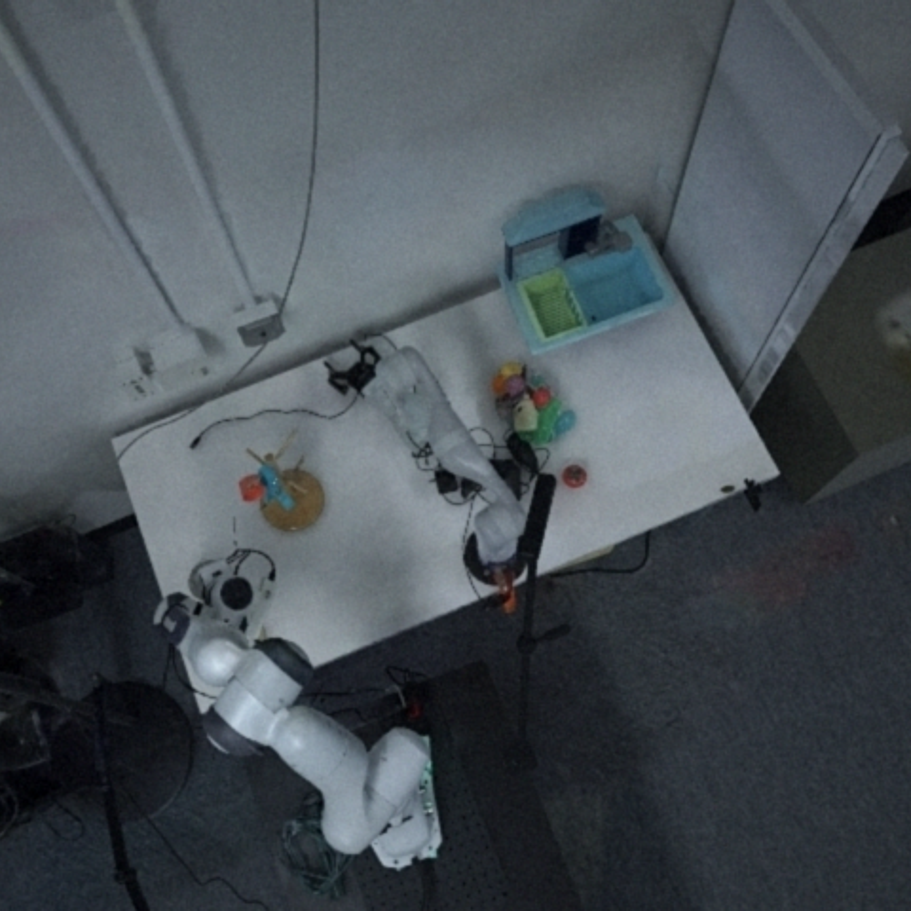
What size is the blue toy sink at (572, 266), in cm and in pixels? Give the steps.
Real size ≈ 40.3 cm
Opposite edges: (505, 294), (645, 238)
Apparent size = √((645 - 505)² + (294 - 238)²) = 151 px
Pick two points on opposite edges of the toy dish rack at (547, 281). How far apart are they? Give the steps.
Real size ≈ 13.3 cm
Opposite edges: (527, 314), (574, 295)
Apparent size = √((574 - 527)² + (314 - 295)²) = 51 px
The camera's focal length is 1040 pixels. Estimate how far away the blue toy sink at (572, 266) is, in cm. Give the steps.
Depth = focal length · real size / apparent size = 1040 · 40.3 / 151 = 277.6 cm
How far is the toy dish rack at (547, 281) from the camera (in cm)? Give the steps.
Depth = focal length · real size / apparent size = 1040 · 13.3 / 51 = 271.2 cm
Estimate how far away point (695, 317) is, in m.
2.894
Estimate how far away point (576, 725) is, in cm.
315.5
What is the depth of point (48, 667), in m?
3.272
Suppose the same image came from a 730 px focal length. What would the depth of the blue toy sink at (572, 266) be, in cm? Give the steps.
Depth = focal length · real size / apparent size = 730 · 40.3 / 151 = 194.8 cm
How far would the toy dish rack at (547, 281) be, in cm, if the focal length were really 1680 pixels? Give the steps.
Depth = focal length · real size / apparent size = 1680 · 13.3 / 51 = 438.1 cm
